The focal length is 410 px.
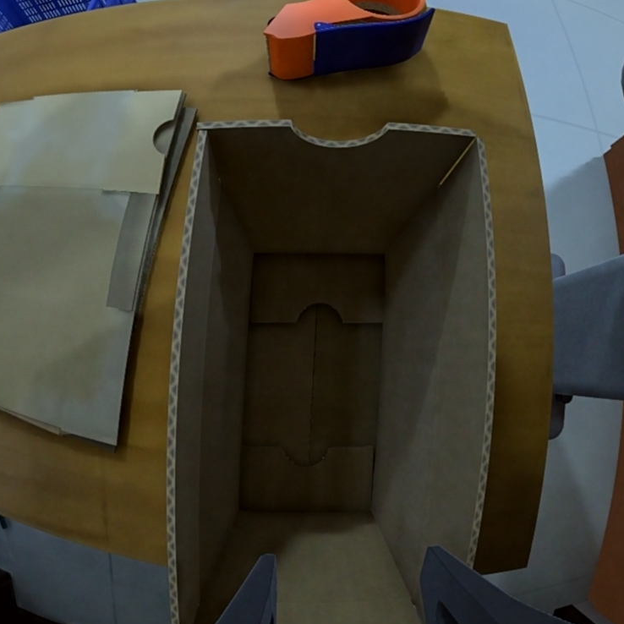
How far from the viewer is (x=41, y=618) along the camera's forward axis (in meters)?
0.915

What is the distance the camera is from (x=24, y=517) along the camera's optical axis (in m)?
0.273

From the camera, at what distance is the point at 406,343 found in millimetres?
223

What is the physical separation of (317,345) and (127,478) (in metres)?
0.186

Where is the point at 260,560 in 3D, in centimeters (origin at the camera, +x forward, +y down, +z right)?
(8.3, 5.8, -1.2)

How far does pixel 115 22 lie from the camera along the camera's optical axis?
0.327 m

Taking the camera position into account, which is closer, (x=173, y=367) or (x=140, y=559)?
(x=173, y=367)

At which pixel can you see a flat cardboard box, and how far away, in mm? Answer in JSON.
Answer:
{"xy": [171, 172], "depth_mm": 302}

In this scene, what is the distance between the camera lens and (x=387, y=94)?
32.1 centimetres

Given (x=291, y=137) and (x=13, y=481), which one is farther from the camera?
(x=13, y=481)

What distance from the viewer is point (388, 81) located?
0.323 m

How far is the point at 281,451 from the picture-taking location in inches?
11.06

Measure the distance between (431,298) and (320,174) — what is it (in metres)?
0.075

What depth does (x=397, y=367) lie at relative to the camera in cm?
24.0

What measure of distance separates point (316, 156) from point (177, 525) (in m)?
0.140

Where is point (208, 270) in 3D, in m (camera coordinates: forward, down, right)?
(0.160, -0.017, -0.042)

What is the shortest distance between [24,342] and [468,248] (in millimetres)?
327

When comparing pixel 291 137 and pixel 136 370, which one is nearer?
pixel 291 137
